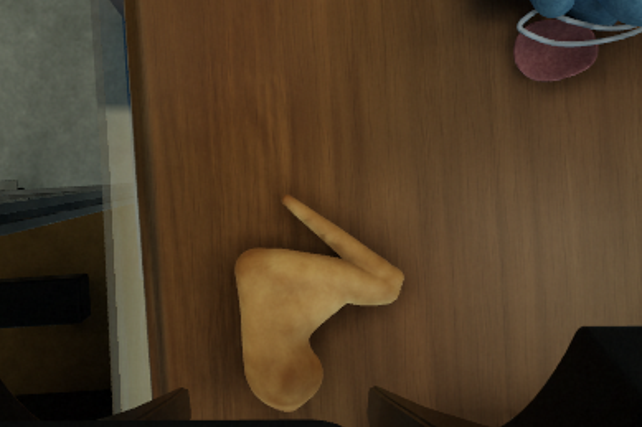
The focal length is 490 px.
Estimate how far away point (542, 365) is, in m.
0.184
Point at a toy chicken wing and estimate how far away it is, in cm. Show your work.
Pixel: (283, 309)
Edge pixels: (245, 376), (349, 234)
Size in the image = √((349 − 245)² + (376 − 234)²) = 176 px
Actual size ≈ 6.0 cm
Depth = focal length × actual size / size in the image = 490 × 6.0 / 176 = 16.7 cm
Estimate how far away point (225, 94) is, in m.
0.187
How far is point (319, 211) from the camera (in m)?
0.186
